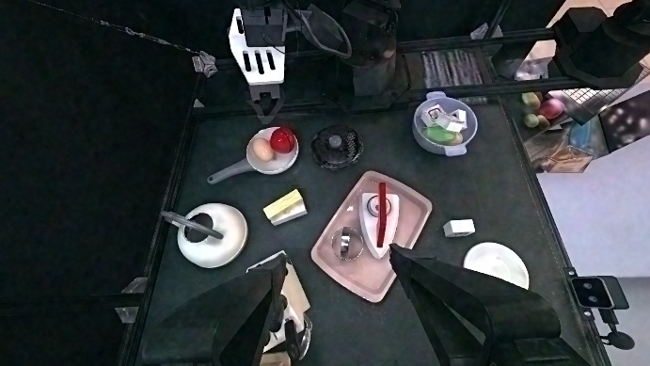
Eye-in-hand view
What forward advance puts the fingertips level with the spot at pixel column 43, row 249 in millimetres?
148 mm

Does the white kettle near column 220, row 234 appear on the left or right relative to the tool tip?
left

Should the jaws be shifted right to match up with the spot at pixel column 193, row 276? Answer yes or no.
no

What distance along the pointing axis separates the jaws from the white kettle near column 220, row 234 in millimetres?
218 mm

